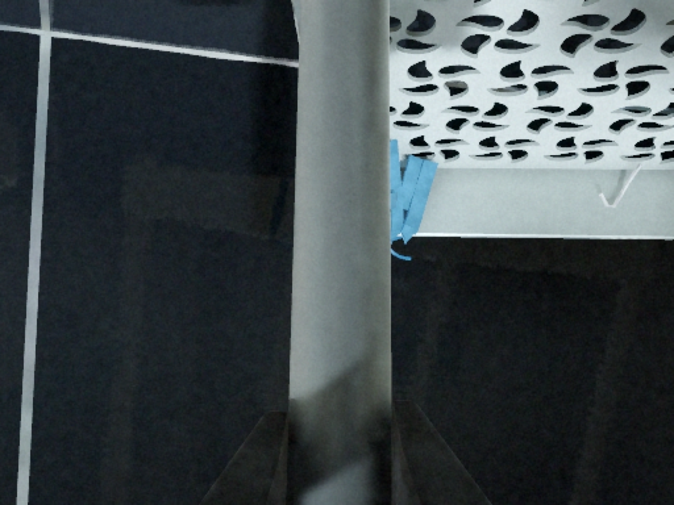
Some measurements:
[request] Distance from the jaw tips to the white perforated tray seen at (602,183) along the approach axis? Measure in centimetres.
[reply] 19.6 centimetres
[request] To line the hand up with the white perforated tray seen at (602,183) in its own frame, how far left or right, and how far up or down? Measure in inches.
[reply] Right: 4.1 inches, down: 2.0 inches
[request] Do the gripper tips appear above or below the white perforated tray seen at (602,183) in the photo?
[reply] Below
